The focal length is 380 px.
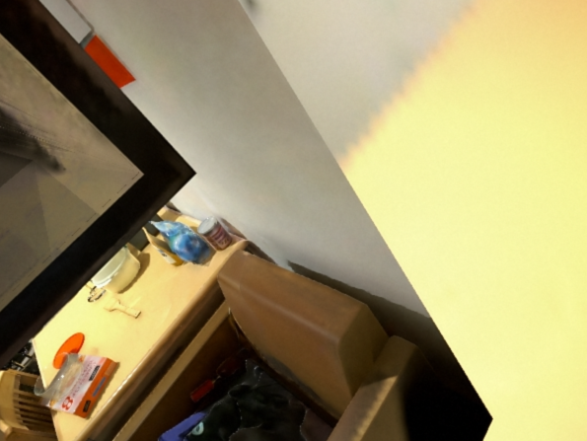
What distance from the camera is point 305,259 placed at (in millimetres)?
1215

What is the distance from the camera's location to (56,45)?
39.5 centimetres

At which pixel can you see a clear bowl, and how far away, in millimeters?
[61,385], 1264 millimeters

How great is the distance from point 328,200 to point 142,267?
1.272m

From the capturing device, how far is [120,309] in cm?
158.9

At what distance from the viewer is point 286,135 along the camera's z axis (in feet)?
2.193

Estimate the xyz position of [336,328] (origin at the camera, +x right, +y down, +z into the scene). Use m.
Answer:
(0.102, 0.253, 0.891)

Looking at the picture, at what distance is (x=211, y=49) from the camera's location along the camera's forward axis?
602 mm

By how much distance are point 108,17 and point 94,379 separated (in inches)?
44.37

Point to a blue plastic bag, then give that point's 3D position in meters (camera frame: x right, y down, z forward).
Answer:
[179, 241], at (-0.446, 0.080, 1.479)

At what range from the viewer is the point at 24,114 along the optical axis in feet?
1.249

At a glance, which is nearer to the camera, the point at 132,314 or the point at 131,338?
the point at 131,338

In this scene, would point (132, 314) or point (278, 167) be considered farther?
point (132, 314)

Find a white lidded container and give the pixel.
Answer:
(117, 278)

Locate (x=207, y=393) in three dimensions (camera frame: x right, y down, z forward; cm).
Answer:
(-30.0, 60.3, 132.3)

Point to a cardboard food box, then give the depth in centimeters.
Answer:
(91, 380), 128.6 centimeters

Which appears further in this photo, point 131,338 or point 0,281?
point 131,338

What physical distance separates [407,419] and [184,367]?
0.736m

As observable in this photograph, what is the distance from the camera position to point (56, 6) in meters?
0.834

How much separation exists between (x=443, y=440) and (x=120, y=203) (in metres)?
1.139

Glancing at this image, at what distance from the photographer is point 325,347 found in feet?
2.968
